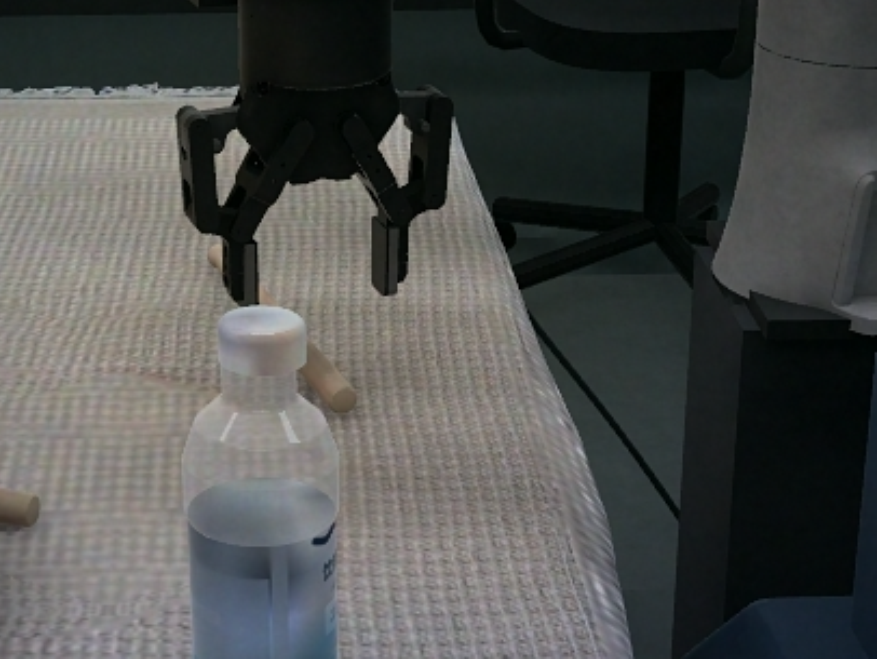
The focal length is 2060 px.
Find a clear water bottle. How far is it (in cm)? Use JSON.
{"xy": [277, 543], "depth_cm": 70.6}
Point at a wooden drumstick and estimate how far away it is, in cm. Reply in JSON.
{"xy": [335, 387], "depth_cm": 103.0}
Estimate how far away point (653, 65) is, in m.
2.827
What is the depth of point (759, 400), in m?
1.161
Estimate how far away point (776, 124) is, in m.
1.151
